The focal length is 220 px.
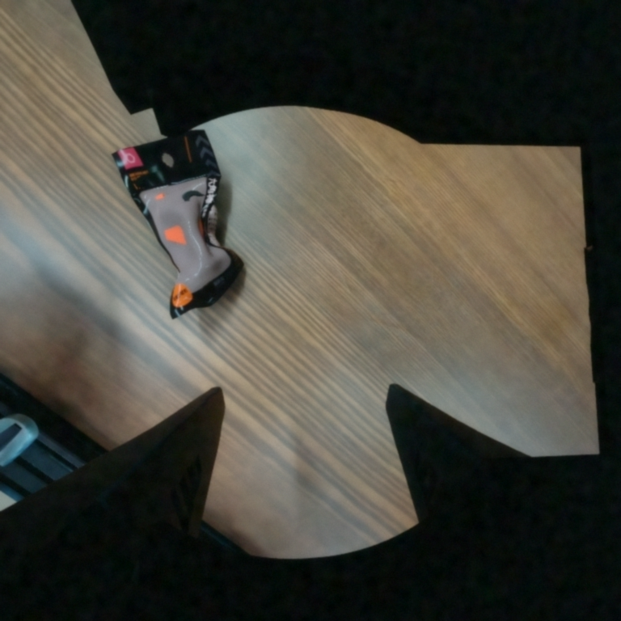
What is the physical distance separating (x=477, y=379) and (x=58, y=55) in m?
0.476

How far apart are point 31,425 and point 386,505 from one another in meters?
0.327

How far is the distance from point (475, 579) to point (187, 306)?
18.9cm

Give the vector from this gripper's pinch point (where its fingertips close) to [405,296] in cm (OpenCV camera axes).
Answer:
(9.5, -5.6, 11.2)

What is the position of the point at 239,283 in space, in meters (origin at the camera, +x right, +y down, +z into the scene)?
(-0.066, -0.025, 0.202)

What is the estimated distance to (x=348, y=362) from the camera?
0.215 m

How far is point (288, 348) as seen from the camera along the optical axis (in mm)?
210

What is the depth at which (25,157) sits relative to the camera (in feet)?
0.599

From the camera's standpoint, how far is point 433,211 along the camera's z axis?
0.212m

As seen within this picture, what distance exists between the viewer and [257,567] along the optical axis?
1.2 centimetres

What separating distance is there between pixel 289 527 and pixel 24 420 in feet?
0.820

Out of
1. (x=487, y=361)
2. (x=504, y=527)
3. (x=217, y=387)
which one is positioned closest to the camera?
(x=504, y=527)

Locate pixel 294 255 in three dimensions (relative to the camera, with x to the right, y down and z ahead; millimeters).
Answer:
(-15, -51, 204)

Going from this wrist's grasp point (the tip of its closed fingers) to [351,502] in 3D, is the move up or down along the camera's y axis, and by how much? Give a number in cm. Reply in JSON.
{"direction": "down", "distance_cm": 15.6}

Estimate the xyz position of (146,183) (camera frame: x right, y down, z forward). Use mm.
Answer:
(-134, -104, 179)

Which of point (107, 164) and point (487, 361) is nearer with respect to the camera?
point (107, 164)

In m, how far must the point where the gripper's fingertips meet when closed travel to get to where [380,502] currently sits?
0.214

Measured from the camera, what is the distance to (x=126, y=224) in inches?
7.55

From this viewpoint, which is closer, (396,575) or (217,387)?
(396,575)

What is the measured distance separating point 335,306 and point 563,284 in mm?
242

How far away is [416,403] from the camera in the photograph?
3.18 inches

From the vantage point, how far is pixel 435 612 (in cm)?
1.0

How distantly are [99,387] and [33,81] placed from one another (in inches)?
10.32

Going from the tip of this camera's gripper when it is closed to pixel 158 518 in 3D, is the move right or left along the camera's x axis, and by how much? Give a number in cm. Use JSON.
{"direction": "left", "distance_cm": 3.6}

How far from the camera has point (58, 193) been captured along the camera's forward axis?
0.611 ft

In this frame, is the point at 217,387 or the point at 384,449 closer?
the point at 217,387

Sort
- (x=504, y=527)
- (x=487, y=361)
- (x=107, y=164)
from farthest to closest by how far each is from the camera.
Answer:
(x=487, y=361)
(x=107, y=164)
(x=504, y=527)
